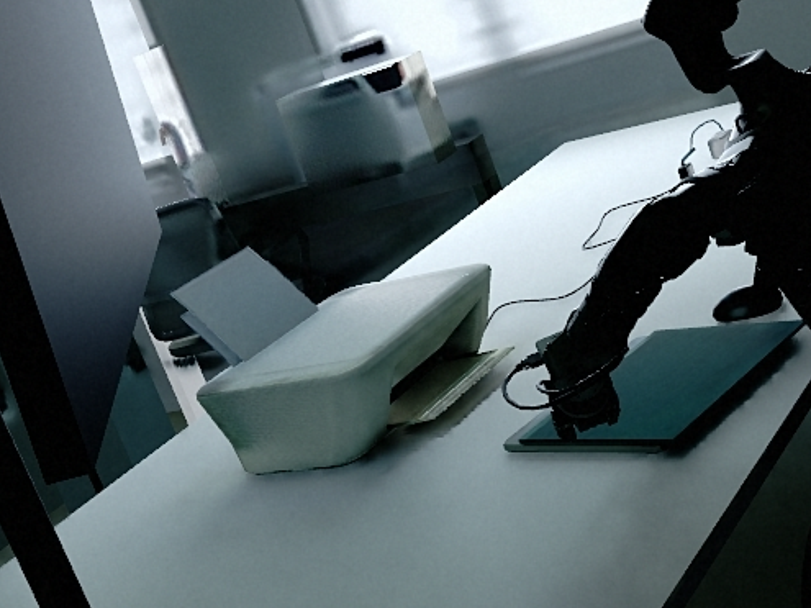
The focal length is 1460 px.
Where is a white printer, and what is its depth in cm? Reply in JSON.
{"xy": [326, 413], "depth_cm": 210.9}
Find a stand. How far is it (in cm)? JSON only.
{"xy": [69, 238], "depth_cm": 94.6}
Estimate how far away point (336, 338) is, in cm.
225.5
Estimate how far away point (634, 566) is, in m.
1.534
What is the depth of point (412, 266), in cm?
323.2
